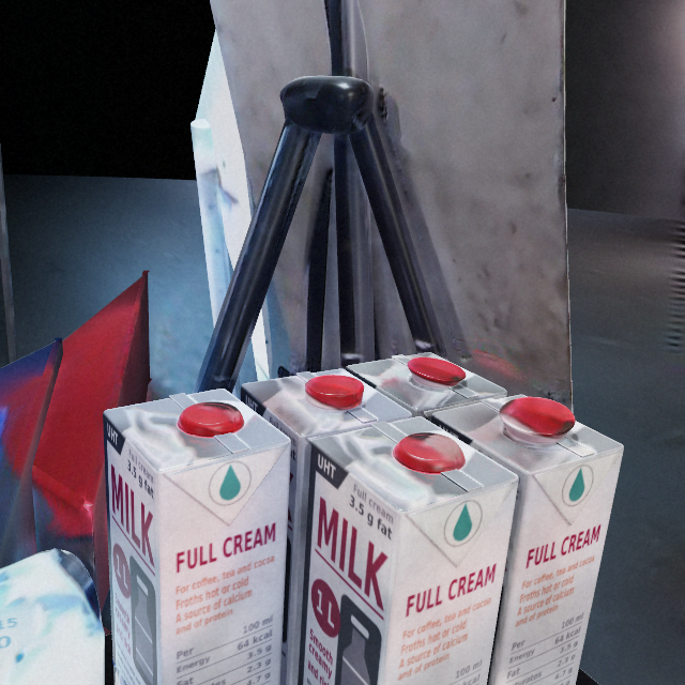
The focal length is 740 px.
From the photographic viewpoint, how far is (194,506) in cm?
33.5

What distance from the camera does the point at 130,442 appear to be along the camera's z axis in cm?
34.5

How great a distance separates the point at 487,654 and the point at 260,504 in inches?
5.29

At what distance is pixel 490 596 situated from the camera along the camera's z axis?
0.35 meters

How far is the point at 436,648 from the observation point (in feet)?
1.11

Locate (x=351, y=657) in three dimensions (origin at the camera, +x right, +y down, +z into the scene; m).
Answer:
(0.004, 0.148, 0.348)

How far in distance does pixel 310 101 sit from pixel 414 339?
0.19m

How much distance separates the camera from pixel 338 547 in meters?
0.35

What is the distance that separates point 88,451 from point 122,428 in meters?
1.08

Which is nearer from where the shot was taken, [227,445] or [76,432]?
[227,445]

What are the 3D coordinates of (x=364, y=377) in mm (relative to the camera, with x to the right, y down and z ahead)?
(13, 21, 443)

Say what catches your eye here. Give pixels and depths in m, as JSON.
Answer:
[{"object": "milk carton", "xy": [173, 595], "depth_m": 0.344}]

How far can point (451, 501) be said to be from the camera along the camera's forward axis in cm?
31.5

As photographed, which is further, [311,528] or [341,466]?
[311,528]

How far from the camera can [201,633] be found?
36.0 centimetres

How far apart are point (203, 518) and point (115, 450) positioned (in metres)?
0.06

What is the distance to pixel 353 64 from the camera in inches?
21.97

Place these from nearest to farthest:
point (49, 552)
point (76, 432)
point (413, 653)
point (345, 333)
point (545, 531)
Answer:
point (413, 653) → point (545, 531) → point (49, 552) → point (345, 333) → point (76, 432)
